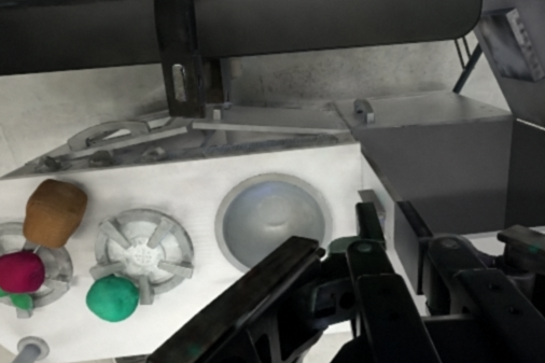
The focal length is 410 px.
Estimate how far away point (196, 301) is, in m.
0.608
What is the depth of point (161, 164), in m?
0.533
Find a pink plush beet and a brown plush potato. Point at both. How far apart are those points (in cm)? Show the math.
Pink plush beet: pixel (5, 277), depth ≈ 49.9 cm
Brown plush potato: pixel (51, 208), depth ≈ 47.7 cm
Difference in the image plane ≈ 11.0 cm
Depth difference = 49.9 − 47.7 = 2.2 cm
Total distance = √(difference in the image plane² + depth difference²) = √(11.0² + 2.2²) = 11.2 cm
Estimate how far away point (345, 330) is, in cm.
64.2
